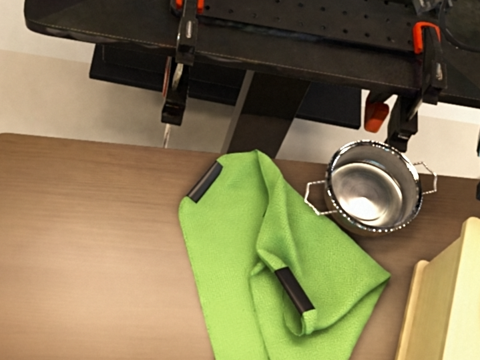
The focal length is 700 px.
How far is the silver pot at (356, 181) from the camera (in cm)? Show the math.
Physical size ≈ 9.9 cm
Edges: (327, 166), (417, 212)
Apparent size = sqrt((417 - 327)^2 + (212 - 166)^2) = 101 px
Distance = focal length * physical size / apparent size = 700 * 9.9 / 101 = 68.6 cm
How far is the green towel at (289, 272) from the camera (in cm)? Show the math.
Physical size ≈ 16.7 cm
Edges: (213, 352), (336, 224)
Apparent size = sqrt((336 - 213)^2 + (352 - 224)^2) = 178 px
Distance = focal length * physical size / apparent size = 700 * 16.7 / 178 = 65.7 cm
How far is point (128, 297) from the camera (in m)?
0.614
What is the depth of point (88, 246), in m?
0.624
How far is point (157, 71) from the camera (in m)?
1.352
